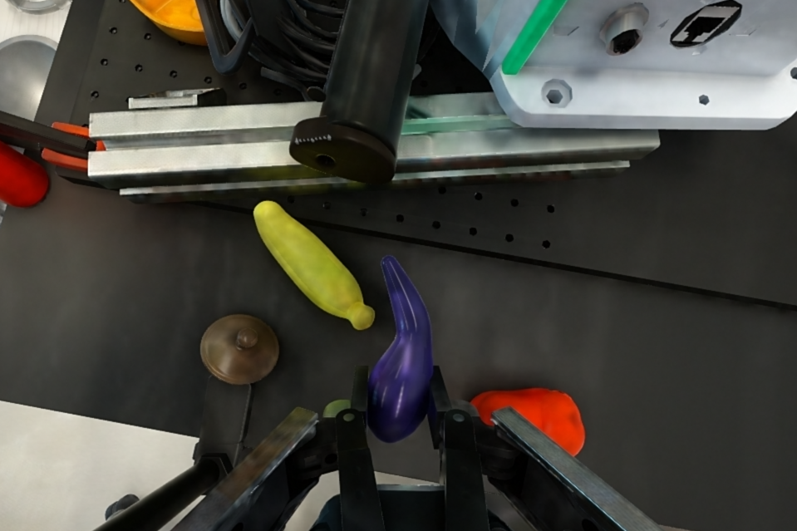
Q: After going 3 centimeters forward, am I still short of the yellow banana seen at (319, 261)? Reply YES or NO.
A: YES
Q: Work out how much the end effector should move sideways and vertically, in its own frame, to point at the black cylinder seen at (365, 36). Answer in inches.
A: The alignment correction needed for the black cylinder seen at (365, 36) in the end effector's frame is 0.6 inches left and 6.4 inches up.
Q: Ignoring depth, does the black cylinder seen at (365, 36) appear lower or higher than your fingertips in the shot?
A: The black cylinder seen at (365, 36) is higher in the shot.
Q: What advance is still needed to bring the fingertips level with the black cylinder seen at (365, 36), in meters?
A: To be level with the black cylinder seen at (365, 36), the gripper must still advance 0.040 meters.
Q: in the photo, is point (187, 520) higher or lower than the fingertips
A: In the photo, point (187, 520) appears lower than the fingertips.
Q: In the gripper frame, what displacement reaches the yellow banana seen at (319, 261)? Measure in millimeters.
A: The TCP reaches the yellow banana seen at (319, 261) after a tool-frame translation of 47 millimeters left, 52 millimeters up and 52 millimeters forward.
